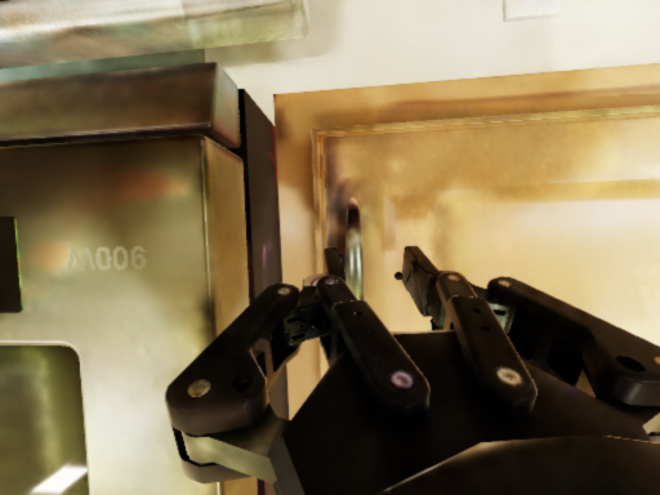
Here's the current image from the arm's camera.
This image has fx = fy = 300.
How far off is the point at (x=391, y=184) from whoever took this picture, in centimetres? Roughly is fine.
19 cm
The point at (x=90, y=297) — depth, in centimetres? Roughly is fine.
14 cm
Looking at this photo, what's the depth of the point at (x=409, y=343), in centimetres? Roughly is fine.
9 cm
